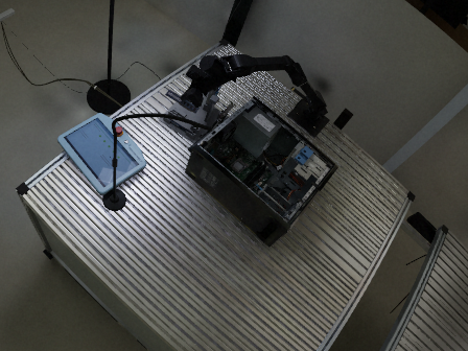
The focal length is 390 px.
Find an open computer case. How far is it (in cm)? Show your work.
Pixel: (314, 165)
Endpoints: (215, 128), (305, 209)
Size in pixels = √((305 − 215)² + (209 − 128)²) = 121 px
Actual size ≈ 41.6 cm
Depth = focal length × actual size / size in pixels = 390 × 41.6 / 121 = 134.1 cm
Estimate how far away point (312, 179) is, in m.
1.37
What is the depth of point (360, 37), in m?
2.05
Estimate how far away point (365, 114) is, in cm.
239.3
